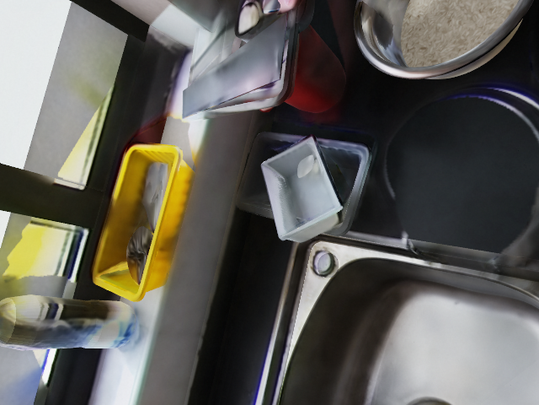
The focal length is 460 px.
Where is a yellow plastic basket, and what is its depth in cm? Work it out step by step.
Location: (166, 240)
Edges: (123, 297), (165, 144)
Apparent size = sqrt((165 - 123)^2 + (297 - 144)^2) = 159 px
Actual size ≈ 21.8 cm
Depth = focal length * actual size / apparent size = 460 * 21.8 / 159 = 63.1 cm
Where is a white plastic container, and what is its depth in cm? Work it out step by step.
Location: (298, 199)
Edges: (270, 203), (332, 178)
Apparent size = sqrt((332 - 270)^2 + (203 - 178)^2) = 67 px
Actual size ≈ 9.6 cm
Depth = focal length * actual size / apparent size = 460 * 9.6 / 67 = 65.9 cm
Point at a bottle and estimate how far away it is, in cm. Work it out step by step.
Location: (68, 327)
Edges: (67, 298), (67, 348)
Apparent size = 348 - 298 = 50 px
Actual size ≈ 6.5 cm
Depth = focal length * actual size / apparent size = 460 * 6.5 / 50 = 59.8 cm
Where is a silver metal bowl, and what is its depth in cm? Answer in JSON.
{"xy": [381, 15], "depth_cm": 66.0}
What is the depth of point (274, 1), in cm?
60.3
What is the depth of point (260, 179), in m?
0.758
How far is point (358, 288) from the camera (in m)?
0.723
